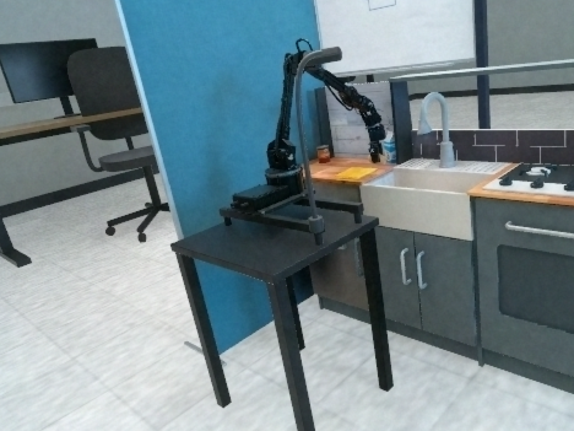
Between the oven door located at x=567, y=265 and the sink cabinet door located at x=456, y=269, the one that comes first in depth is the oven door.
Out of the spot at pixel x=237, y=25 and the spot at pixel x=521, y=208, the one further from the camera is the spot at pixel x=237, y=25.
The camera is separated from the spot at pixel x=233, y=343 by 1.64 m.
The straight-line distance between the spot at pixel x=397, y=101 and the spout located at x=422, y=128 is 0.20 m.
